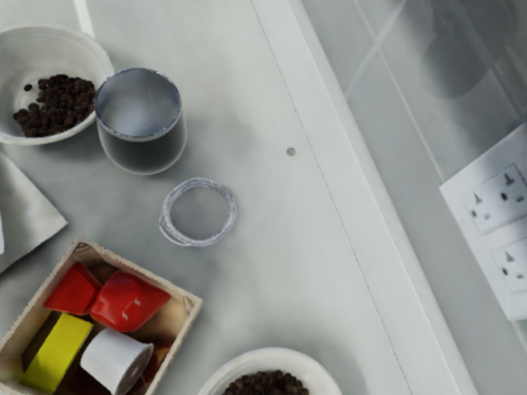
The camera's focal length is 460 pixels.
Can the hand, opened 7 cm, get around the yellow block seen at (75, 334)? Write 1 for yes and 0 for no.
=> 1
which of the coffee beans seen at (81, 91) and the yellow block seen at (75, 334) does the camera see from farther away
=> the coffee beans
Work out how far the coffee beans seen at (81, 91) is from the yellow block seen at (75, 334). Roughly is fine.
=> 27 cm
